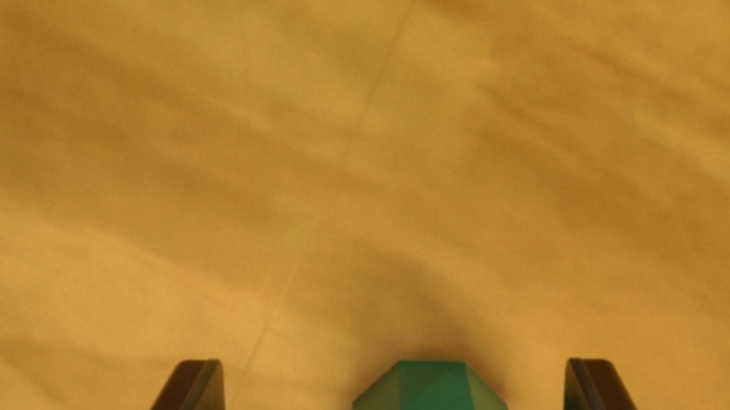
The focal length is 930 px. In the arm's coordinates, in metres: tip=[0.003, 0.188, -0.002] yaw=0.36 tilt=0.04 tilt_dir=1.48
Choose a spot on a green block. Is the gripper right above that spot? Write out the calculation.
Green block: pixel (431, 399)
Going straight down, the gripper lands at: (392, 288)
Error right in the image ≈ 0.007 m
Error up in the image ≈ -0.018 m
Image right, in the arm's axes = (cos(yaw), sin(yaw)) = (cos(0.36), sin(0.36)) = (0.936, 0.352)
Image up, in the arm's axes = (-sin(yaw), cos(yaw)) = (-0.352, 0.936)
Move = error right × image right + error up × image up = 0.007 × (0.936, 0.352) + (-0.018) × (-0.352, 0.936) = (0.013, -0.014) m
New position = tip + move = (0.003, 0.188) + (0.013, -0.014) = (0.016, 0.174) m
Distance to move = √(0.013² + (-0.014)²) = 0.019 m
Lined up (within 0.02 m)? 0.019 < 0.02, so yes
